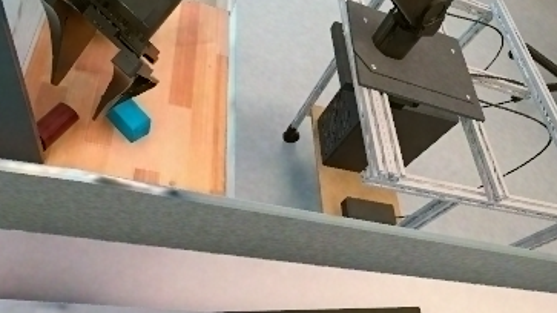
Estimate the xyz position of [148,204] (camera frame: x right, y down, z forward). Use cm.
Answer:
(-8.2, 3.0, 24.6)

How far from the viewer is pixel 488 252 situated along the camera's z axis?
0.322m

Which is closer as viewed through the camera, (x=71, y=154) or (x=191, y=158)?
(x=71, y=154)

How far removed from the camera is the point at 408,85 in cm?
63.7

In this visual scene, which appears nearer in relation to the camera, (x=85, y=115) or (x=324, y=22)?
(x=85, y=115)

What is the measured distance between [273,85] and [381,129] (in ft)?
3.043

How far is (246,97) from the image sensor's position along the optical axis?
53.87 inches

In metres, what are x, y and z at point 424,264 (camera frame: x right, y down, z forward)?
(0.122, 0.092, 0.342)

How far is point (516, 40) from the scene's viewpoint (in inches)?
35.08

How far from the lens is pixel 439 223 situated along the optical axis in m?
1.384

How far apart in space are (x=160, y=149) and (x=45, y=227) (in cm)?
22.4

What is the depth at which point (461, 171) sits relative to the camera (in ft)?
5.202

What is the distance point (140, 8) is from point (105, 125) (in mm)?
221

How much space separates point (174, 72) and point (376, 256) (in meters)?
0.379

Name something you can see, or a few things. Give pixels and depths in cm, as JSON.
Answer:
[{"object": "dark red cylinder", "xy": [60, 120], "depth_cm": 42.5}]

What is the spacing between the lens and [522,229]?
60.29 inches

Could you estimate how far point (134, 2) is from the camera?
0.292m

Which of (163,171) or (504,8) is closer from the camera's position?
(163,171)
